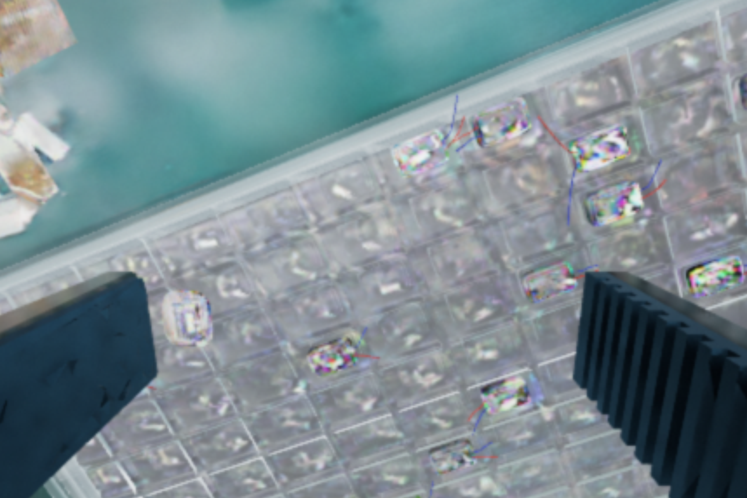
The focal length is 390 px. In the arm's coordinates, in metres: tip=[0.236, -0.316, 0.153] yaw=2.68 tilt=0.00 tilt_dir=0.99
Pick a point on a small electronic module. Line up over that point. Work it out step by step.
Small electronic module: pixel (194, 307)
Where the gripper would land: (381, 231)
Gap right in the image ≈ -0.085 m
Gap up in the image ≈ -0.033 m
Image right, in the arm's axes = (cos(yaw), sin(yaw)) = (cos(2.68), sin(2.68)) = (-0.895, 0.445)
Image up, in the arm's axes = (-sin(yaw), cos(yaw)) = (-0.445, -0.895)
Move = gap right · image right + gap up · image up = -0.085 · (-0.895, 0.445) + (-0.033) · (-0.445, -0.895) = (0.091, -0.008) m
New position = tip + move = (0.236, -0.316) + (0.091, -0.008) = (0.327, -0.324) m
Distance to move = √(0.091² + (-0.008)²) = 0.091 m
Lined up before moving (within 0.02 m)? 0.091 ≥ 0.02, so no
